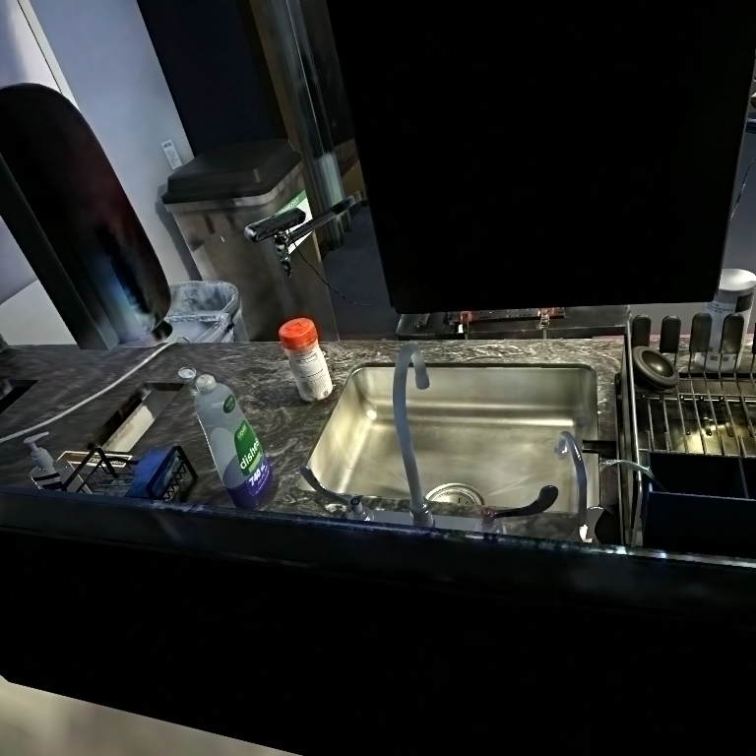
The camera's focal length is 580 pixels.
- How much is the width of the red lidded bottle located at (311, 368)? In centimeters, please. Round it. Say it as you would aloud.
- Seven centimetres
- Need the closer of the black wire holder located at (65, 484) and the faucet handle located at (487, 518) to the camera.
- The faucet handle
- Can you estimate how wide the dish soap bottle located at (246, 487) actually is? In centimeters, please. Round it. Say it as you would aloud.
- Nine centimetres
- Which has the larger depth value, the dish soap bottle located at (246, 487) or the red lidded bottle located at (311, 368)?
- The red lidded bottle
